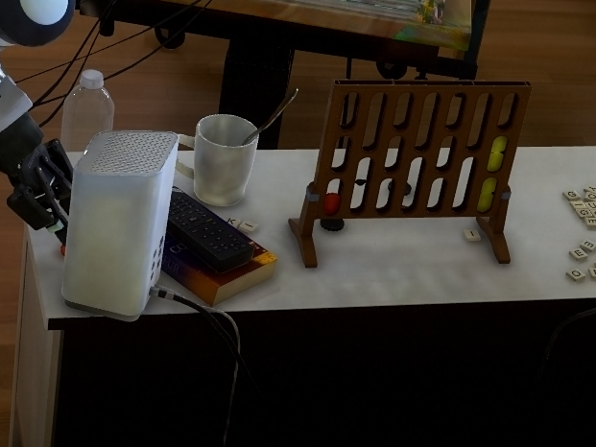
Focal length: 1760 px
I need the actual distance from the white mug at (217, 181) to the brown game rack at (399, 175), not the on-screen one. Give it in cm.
Looks like 24cm.
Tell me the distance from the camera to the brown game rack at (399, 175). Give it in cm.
Close to 223cm.
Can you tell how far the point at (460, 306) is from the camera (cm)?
I'd say 222cm.
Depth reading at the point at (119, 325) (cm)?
That's 211cm.
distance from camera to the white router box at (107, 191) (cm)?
It's roughly 199cm from the lens.
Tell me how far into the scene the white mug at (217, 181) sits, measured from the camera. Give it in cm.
It's 229cm away.
